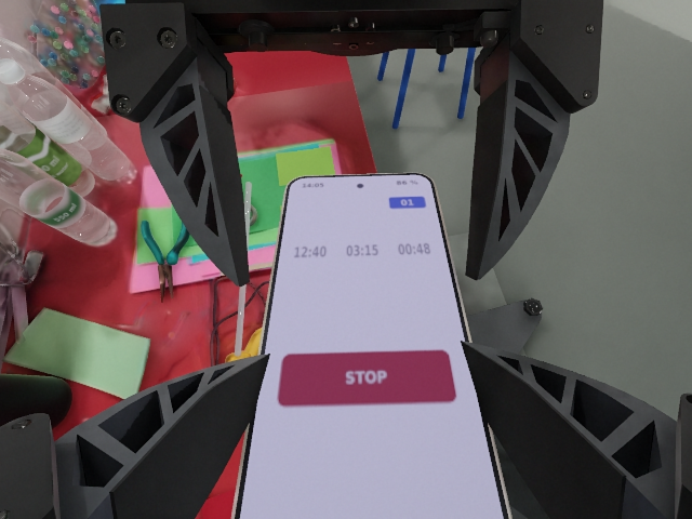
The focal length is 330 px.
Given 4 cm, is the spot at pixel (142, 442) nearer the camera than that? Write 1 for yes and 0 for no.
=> 0
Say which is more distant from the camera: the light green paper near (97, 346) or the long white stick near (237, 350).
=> The light green paper.
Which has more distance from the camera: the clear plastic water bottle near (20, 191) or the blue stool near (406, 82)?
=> The blue stool.
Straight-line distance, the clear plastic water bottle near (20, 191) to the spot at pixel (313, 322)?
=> 54.9 cm.
